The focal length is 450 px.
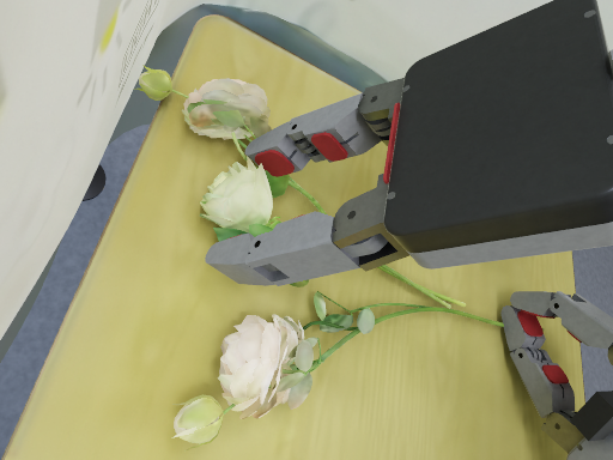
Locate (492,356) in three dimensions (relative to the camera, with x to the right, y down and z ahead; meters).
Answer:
(0.216, 0.147, 0.519)

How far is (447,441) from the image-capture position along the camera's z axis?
0.451m

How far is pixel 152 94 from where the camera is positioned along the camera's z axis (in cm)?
39.3

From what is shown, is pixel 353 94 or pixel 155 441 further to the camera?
pixel 353 94

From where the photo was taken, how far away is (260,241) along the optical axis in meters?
0.310

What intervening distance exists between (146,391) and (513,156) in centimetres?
29.6

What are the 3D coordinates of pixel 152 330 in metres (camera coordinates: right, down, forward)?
(-0.121, 0.079, 0.353)

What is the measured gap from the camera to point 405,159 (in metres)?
0.261

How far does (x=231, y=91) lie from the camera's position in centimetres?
37.3

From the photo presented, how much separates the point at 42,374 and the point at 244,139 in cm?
26.8

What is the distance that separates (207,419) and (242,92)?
254mm

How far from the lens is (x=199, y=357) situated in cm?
36.3

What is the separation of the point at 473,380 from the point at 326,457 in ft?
0.659

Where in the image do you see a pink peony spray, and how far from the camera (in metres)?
(260, 385), 0.300 metres

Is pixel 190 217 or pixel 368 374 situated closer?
pixel 190 217

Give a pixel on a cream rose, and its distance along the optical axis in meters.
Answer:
[250,209], 0.371 meters

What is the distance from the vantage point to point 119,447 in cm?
31.7

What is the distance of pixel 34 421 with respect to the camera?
0.982 ft
